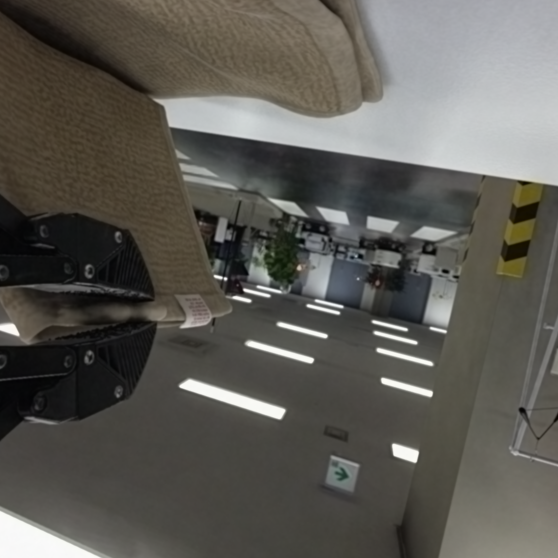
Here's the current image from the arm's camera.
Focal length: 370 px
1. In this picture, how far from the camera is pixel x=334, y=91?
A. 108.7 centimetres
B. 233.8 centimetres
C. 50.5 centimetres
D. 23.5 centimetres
D.
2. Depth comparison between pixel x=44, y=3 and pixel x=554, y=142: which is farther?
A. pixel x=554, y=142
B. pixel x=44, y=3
A.
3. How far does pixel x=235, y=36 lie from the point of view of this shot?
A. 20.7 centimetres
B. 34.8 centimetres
A.
